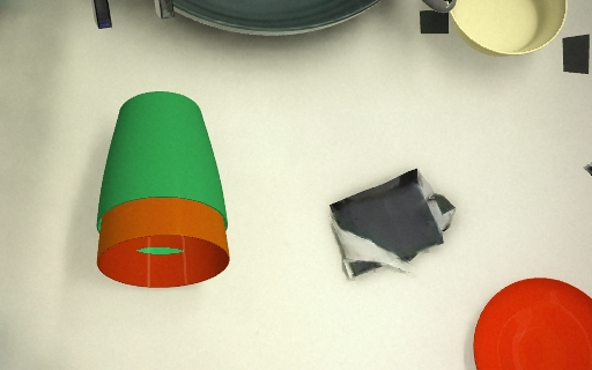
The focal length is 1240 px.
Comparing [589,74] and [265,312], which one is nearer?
[265,312]

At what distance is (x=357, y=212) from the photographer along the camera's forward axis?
2.605 feet

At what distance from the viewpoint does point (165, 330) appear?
0.759 m

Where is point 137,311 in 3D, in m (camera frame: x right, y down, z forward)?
(-0.097, 0.077, 0.761)

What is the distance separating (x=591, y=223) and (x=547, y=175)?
4.3 cm

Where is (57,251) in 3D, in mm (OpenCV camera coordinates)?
(-147, 41, 765)

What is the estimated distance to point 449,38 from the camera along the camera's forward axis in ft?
2.790

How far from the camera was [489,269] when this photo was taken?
31.55 inches

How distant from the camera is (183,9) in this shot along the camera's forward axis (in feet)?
2.585

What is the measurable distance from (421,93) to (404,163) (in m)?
0.053

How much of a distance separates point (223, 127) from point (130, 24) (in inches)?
3.69

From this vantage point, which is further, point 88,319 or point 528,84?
point 528,84

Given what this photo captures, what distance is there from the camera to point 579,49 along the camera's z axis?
2.828ft

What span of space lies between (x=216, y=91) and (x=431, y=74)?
0.146 m

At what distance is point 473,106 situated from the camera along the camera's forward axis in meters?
0.837

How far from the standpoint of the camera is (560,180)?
0.828m

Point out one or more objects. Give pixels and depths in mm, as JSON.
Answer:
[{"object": "orange cup", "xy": [167, 219], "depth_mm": 703}]

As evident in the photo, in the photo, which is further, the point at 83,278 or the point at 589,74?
the point at 589,74
